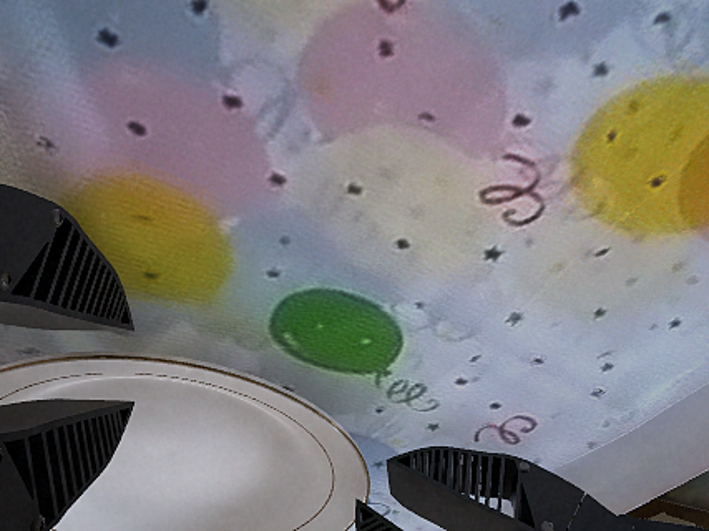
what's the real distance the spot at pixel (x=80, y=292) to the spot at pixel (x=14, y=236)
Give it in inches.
approx 1.1in
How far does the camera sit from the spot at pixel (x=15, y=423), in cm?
The depth is 13.8cm.
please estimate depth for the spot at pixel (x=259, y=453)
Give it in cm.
It's about 25.0cm away.
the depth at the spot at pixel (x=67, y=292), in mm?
About 150mm.
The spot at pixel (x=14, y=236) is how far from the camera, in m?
0.130m, roughly.
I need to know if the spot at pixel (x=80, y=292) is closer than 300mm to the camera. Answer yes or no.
yes
